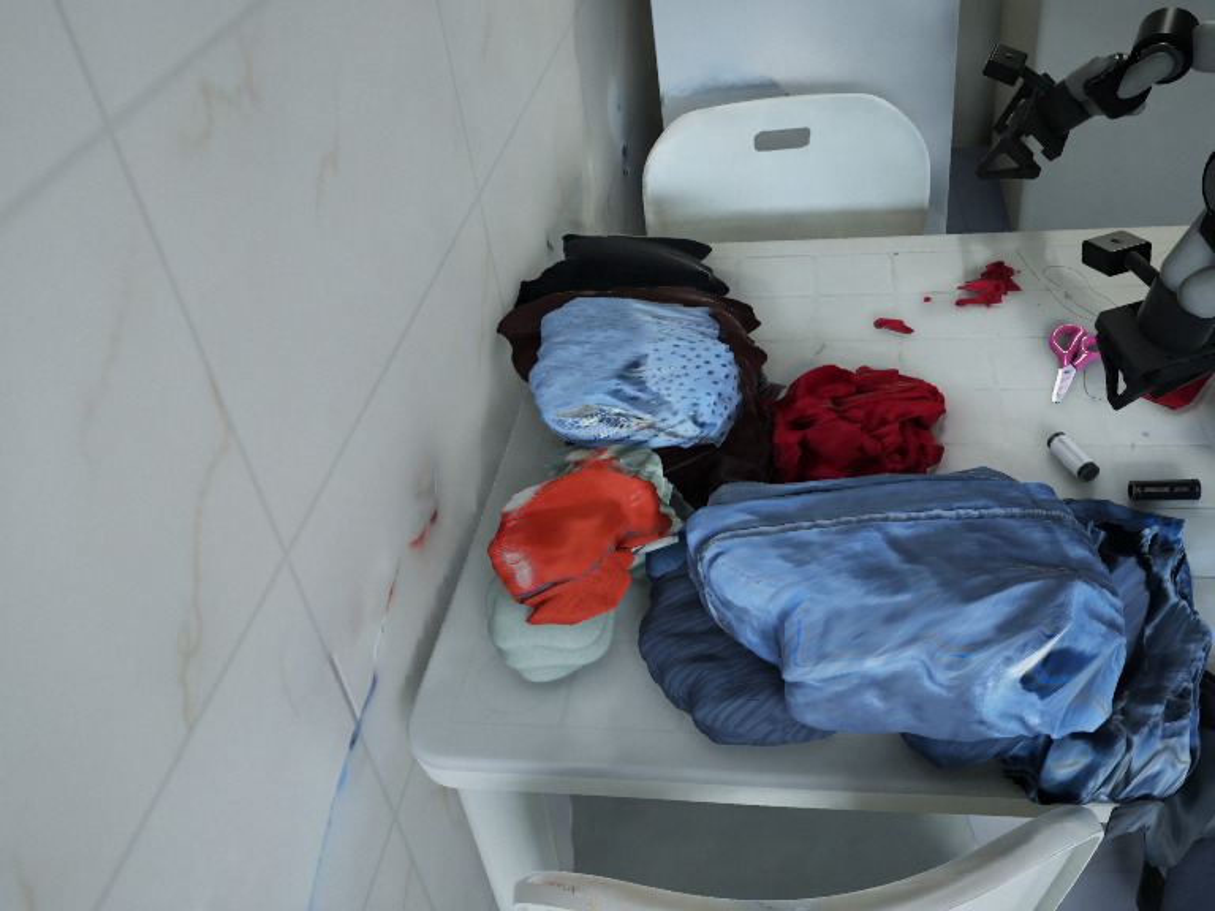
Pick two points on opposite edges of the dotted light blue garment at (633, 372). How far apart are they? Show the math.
True span ≈ 20.1 cm
Opposite edges: (530, 370), (741, 376)
Apparent span = √((741 − 530)² + (376 − 370)²) = 211 px
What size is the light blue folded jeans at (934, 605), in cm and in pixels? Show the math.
True span ≈ 29.0 cm
Opposite edges: (708, 614), (1119, 598)
Apparent span = √((1119 − 708)² + (614 − 598)²) = 411 px
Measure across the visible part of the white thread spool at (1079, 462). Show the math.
True span ≈ 5.8 cm
Opposite edges: (1052, 435), (1094, 478)
Apparent span = √((1094 − 1052)² + (478 − 435)²) = 60 px
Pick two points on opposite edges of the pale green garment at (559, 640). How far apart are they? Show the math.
True span ≈ 10.1 cm
Opposite edges: (487, 620), (604, 654)
Apparent span = √((604 − 487)² + (654 − 620)²) = 122 px
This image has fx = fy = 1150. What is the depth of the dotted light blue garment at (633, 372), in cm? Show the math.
Depth = focal length × true span ÷ apparent span = 1150 × 20.1 ÷ 211 = 109.5 cm
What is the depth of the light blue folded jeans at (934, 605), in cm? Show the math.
Depth = focal length × true span ÷ apparent span = 1150 × 29.0 ÷ 411 = 81.1 cm
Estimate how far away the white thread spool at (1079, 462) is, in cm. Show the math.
Depth = focal length × true span ÷ apparent span = 1150 × 5.8 ÷ 60 = 111.2 cm
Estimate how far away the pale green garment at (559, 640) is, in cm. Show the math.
Depth = focal length × true span ÷ apparent span = 1150 × 10.1 ÷ 122 = 95.2 cm
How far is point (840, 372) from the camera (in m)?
1.191
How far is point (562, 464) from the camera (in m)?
1.067
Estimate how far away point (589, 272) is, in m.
1.358
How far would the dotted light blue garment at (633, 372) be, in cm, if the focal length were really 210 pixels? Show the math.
Depth = focal length × true span ÷ apparent span = 210 × 20.1 ÷ 211 = 20.0 cm
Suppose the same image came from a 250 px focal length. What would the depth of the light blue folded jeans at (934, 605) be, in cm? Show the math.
Depth = focal length × true span ÷ apparent span = 250 × 29.0 ÷ 411 = 17.6 cm
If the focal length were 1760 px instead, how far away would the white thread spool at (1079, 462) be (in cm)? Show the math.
Depth = focal length × true span ÷ apparent span = 1760 × 5.8 ÷ 60 = 170.1 cm
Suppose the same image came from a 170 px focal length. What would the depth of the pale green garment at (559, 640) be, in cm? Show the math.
Depth = focal length × true span ÷ apparent span = 170 × 10.1 ÷ 122 = 14.1 cm
